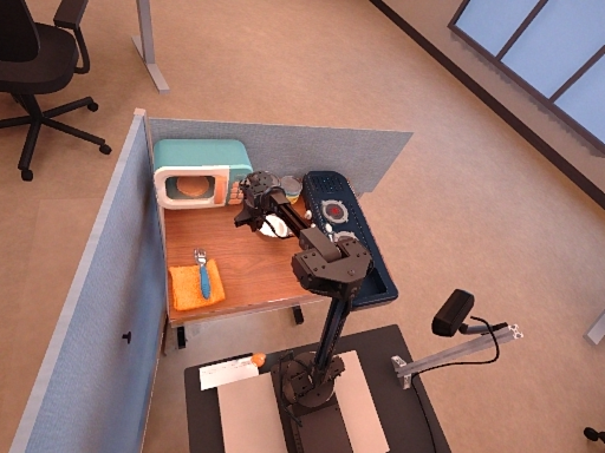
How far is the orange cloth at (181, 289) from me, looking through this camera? 702 millimeters.
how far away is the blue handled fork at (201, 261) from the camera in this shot 753 millimeters.
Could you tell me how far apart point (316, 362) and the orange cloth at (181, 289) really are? 356 millimeters.
